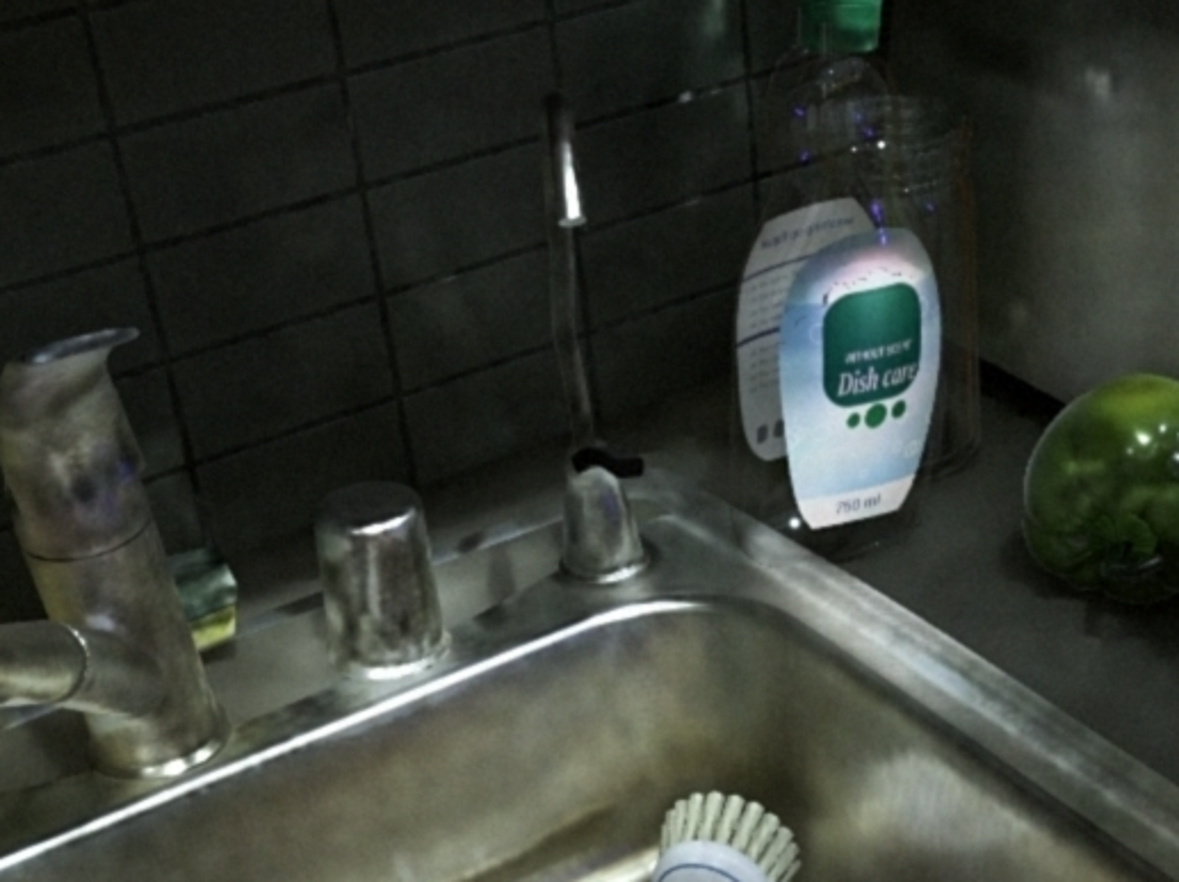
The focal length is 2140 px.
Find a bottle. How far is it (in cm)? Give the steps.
Pixel: (858, 374)
Opposite edges: (833, 560), (844, 52)
Span in pixels = sqrt((844 - 833)**2 + (560 - 52)**2) = 508 px
Real span ~ 20.2 cm
Distance = focal length * real span / span in pixels = 2140 * 20.2 / 508 = 85.1 cm
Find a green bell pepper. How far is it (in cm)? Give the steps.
Pixel: (1134, 452)
Opposite edges: (1109, 596), (1170, 378)
Span in pixels = sqrt((1170 - 1109)**2 + (596 - 378)**2) = 226 px
Real span ~ 8.6 cm
Distance = focal length * real span / span in pixels = 2140 * 8.6 / 226 = 81.4 cm
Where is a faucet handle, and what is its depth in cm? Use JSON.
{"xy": [46, 409], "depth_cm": 69.1}
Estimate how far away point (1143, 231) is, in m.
0.859
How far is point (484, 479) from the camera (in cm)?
97.6
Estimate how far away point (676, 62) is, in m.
0.955
